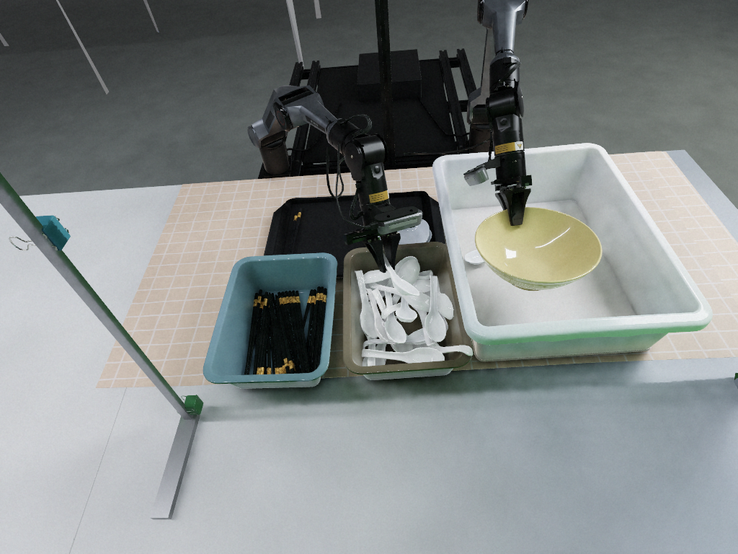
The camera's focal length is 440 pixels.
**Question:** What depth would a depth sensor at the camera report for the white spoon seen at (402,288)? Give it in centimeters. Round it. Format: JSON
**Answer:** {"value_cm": 84}

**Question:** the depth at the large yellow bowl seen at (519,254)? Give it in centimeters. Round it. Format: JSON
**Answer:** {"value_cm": 88}

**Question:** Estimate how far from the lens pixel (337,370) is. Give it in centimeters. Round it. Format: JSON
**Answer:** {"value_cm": 86}

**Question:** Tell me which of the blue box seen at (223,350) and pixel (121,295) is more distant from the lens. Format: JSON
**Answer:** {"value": "pixel (121,295)"}

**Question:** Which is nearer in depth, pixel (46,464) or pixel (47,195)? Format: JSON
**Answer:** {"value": "pixel (46,464)"}

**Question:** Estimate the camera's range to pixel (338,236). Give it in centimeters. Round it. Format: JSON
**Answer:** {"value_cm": 110}

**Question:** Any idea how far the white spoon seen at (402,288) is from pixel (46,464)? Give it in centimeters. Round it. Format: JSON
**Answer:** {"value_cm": 71}

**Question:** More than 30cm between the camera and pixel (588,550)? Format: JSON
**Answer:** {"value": true}

